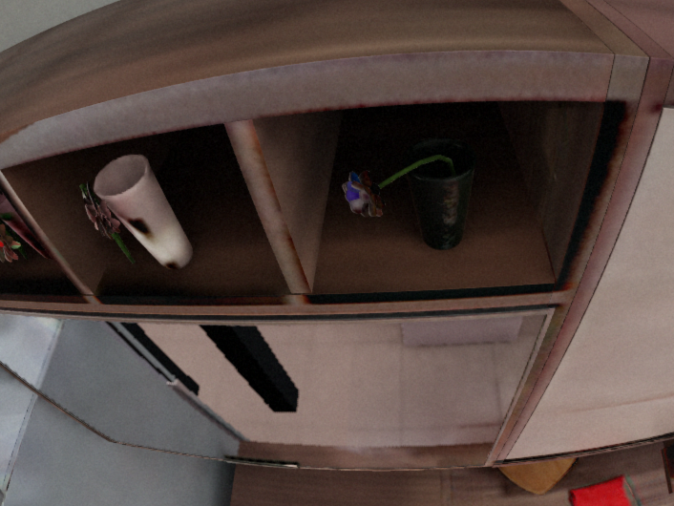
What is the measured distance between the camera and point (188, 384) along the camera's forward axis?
47.9cm

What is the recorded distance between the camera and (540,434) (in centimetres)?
54.8

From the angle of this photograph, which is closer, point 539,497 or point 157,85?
point 157,85

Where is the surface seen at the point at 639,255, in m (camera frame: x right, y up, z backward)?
(0.208, -0.003, -0.251)

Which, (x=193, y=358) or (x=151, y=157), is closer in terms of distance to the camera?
(x=193, y=358)

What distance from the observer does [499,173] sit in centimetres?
36.5

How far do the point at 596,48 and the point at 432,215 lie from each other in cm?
15.5

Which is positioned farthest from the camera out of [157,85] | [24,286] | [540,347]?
[24,286]

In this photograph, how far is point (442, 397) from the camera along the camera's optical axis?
0.442 meters

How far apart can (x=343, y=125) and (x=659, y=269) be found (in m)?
0.339

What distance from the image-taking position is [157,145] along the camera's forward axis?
46.2 cm

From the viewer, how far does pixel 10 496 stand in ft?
1.952

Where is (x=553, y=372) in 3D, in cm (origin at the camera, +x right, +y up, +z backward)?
(21.3, -12.2, -38.7)

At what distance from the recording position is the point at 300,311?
0.332m

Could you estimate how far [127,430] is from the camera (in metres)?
0.718

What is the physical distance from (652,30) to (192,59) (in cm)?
25.5

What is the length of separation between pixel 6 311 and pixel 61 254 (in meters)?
0.201

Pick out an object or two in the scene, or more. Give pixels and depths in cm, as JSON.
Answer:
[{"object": "small dark vase", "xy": [434, 175], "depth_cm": 30.6}, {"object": "white vase", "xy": [120, 177], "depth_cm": 32.4}]
